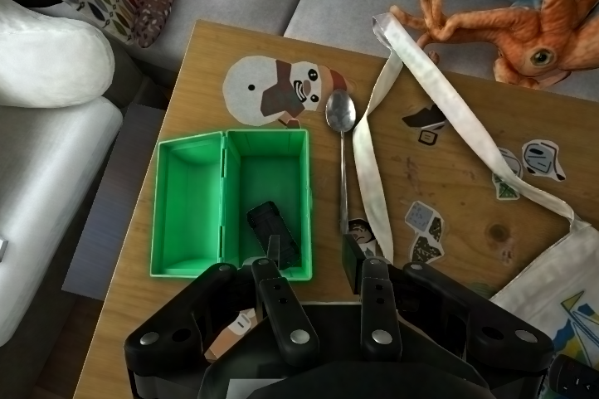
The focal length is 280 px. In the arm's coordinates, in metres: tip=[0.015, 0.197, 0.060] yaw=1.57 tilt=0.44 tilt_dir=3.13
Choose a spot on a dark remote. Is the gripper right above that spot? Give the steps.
Dark remote: at (589, 396)
Where the gripper would land: (300, 247)
Offset right in the picture ≈ 0.266 m
Offset up in the picture ≈ -0.135 m
Picture right, in the arm's axes = (cos(yaw), sin(yaw)) = (cos(1.57), sin(1.57)) = (0.001, 1.000)
Picture up, in the arm's axes = (-sin(yaw), cos(yaw)) = (-1.000, 0.001)
Move = offset right × picture right + offset up × picture up = 0.266 × (0.001, 1.000) + (-0.135) × (-1.000, 0.001) = (0.135, 0.266) m
Target = tip + move = (0.015, 0.197) + (0.135, 0.266) = (0.150, 0.463) m
Length of the move = √(0.135² + 0.266²) = 0.298 m
Lined up (within 0.02 m)? 0.298 ≥ 0.02, so no
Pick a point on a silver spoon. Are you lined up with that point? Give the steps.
Silver spoon: at (335, 119)
Where the gripper would land: (300, 247)
Offset right in the picture ≈ 0.042 m
Offset up in the picture ≈ 0.149 m
Picture right, in the arm's axes = (cos(yaw), sin(yaw)) = (cos(1.57), sin(1.57)) = (0.001, 1.000)
Picture up, in the arm's axes = (-sin(yaw), cos(yaw)) = (-1.000, 0.001)
Move = offset right × picture right + offset up × picture up = 0.042 × (0.001, 1.000) + 0.149 × (-1.000, 0.001) = (-0.149, 0.042) m
Target = tip + move = (0.015, 0.197) + (-0.149, 0.042) = (-0.134, 0.239) m
Length of the move = √((-0.149)² + 0.042²) = 0.155 m
Lined up (within 0.02 m)? 0.155 ≥ 0.02, so no
